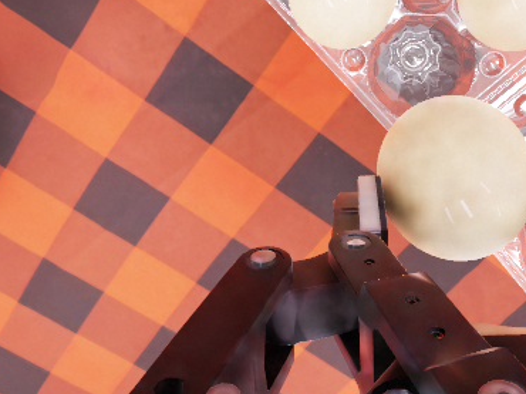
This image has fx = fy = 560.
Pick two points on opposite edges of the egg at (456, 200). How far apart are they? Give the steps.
Actual span ≈ 4.6 cm
Opposite edges: (456, 95), (456, 259)
Apparent span = 259 - 95 = 164 px
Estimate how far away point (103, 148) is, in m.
0.30
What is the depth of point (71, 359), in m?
0.37
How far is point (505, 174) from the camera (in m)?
0.14
